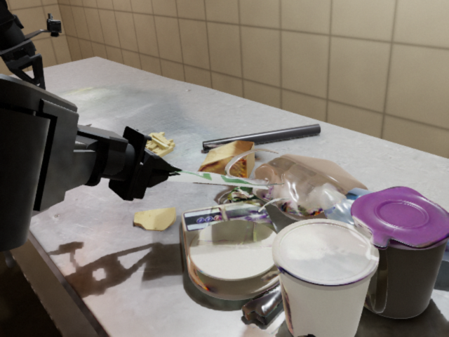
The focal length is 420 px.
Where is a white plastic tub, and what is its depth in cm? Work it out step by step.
Position in the image: (316, 255)
Edge pixels: (275, 265), (366, 294)
Size in the image = sqrt((366 - 275)^2 + (294 - 265)^2) = 96 px
True size ≈ 10.5 cm
Depth = focal length * true size / size in the image = 420 * 10.5 / 96 = 45.9 cm
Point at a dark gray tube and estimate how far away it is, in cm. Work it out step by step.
Position in the image: (266, 136)
Edge pixels: (202, 146), (320, 128)
Size in the image = sqrt((320 - 202)^2 + (146 - 128)^2) = 119 px
True size ≈ 30.2 cm
Depth = focal length * true size / size in the image = 420 * 30.2 / 119 = 106.6 cm
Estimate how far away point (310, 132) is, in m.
1.06
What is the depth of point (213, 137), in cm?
110.6
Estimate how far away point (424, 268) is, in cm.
49.6
